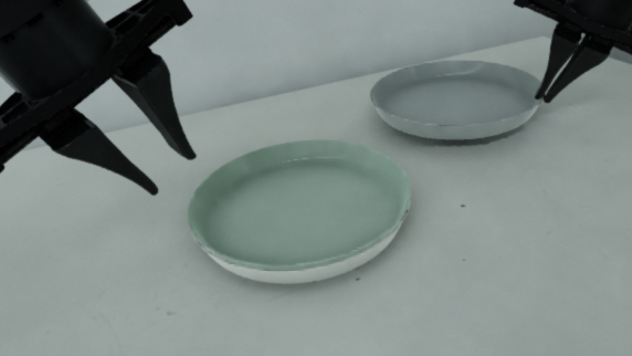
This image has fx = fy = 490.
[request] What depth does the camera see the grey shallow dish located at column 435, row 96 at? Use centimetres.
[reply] 57.1
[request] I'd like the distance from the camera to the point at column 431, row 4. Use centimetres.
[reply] 69.0
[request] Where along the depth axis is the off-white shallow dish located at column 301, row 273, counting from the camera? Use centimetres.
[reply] 33.6
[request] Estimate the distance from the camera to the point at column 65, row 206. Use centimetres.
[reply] 48.1
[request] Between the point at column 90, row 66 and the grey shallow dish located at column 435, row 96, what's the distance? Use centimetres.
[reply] 41.2
